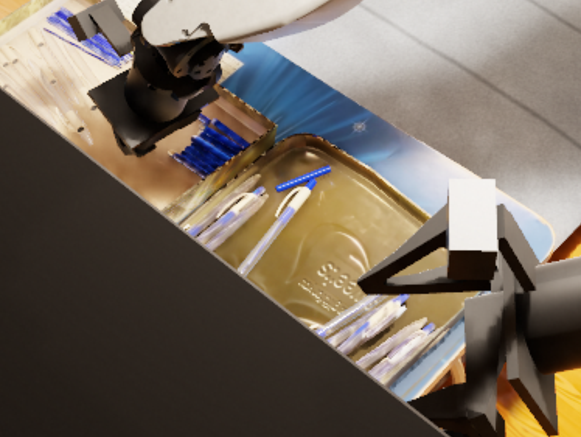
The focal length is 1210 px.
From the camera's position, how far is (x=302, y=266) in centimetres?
109.8

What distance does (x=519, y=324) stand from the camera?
1.987 feet

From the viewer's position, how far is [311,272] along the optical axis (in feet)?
3.586

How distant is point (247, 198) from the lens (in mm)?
1138

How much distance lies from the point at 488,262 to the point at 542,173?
0.822 metres

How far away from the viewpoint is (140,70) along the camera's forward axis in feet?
3.373

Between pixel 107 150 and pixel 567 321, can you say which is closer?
pixel 567 321

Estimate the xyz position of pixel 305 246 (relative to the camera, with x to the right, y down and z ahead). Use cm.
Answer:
(1.4, 2.6, 111.1)

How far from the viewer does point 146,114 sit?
107.7 cm

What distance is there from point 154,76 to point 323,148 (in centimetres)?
21.0

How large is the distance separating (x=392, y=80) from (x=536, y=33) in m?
0.189

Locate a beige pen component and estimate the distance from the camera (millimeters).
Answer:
(52,90), 1226 millimeters

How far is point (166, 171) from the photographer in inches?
46.26

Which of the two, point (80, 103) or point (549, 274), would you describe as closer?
point (549, 274)

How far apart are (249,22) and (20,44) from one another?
448 mm

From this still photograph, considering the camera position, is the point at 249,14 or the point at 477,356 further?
the point at 249,14

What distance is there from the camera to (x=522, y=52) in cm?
144.9

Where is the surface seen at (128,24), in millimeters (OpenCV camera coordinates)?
(-168, -201, 1260)
